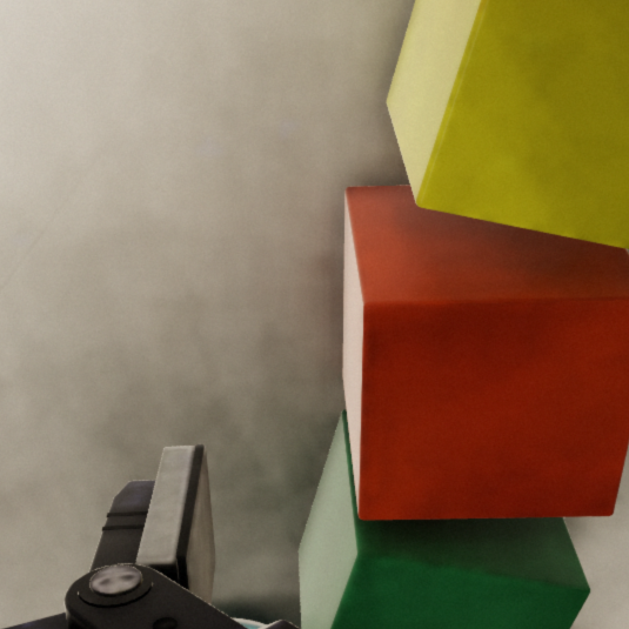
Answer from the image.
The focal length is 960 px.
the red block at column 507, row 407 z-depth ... 6.8 in.
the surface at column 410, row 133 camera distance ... 6.4 in.
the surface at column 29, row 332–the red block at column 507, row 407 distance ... 4.4 in.
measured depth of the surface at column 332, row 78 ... 7.5 in.
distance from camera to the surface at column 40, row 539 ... 9.9 in.
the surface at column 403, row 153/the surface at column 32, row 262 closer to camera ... The surface at column 403, row 153.
